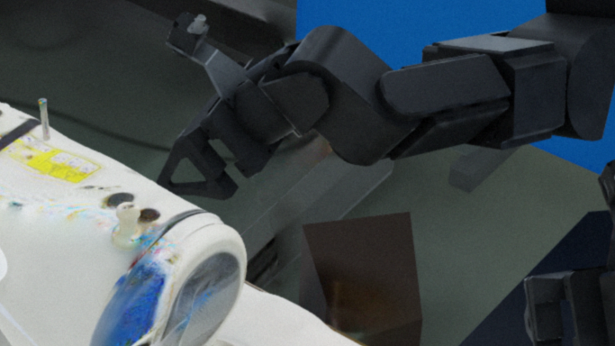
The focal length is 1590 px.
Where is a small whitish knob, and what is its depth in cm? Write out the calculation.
Location: (122, 232)
Opposite edges: (124, 251), (134, 202)
Size in the image = √((134 - 124)² + (251 - 202)²) = 50 px
True size ≈ 3.4 cm
Distance = focal length × true size / size in the image = 1590 × 3.4 / 50 = 108.1 cm
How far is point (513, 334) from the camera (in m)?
2.099
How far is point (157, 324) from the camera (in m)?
1.086
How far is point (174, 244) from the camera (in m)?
1.087
